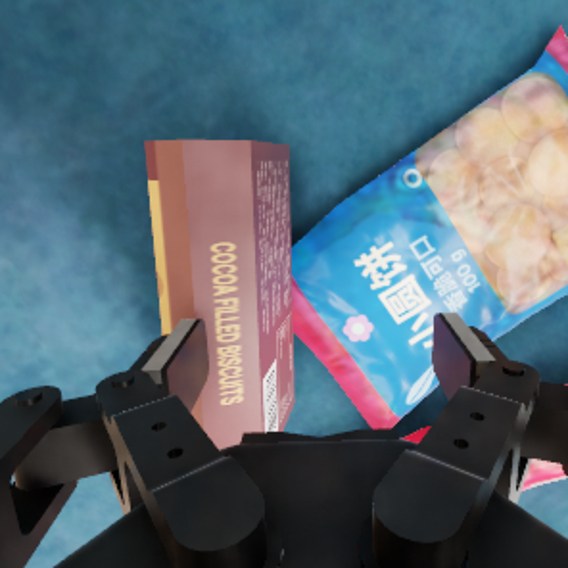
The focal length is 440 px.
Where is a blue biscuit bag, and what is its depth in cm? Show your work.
Pixel: (442, 244)
Edges: (412, 153), (519, 322)
Size in the image = sqrt((519 - 412)**2 + (322 - 153)**2) = 200 px
Real size ~ 10.2 cm
Distance from the camera = focal length * real size / size in the image = 440 * 10.2 / 200 = 22.4 cm
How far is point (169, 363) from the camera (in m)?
0.12
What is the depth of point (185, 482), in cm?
6.3
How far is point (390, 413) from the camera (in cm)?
23.6
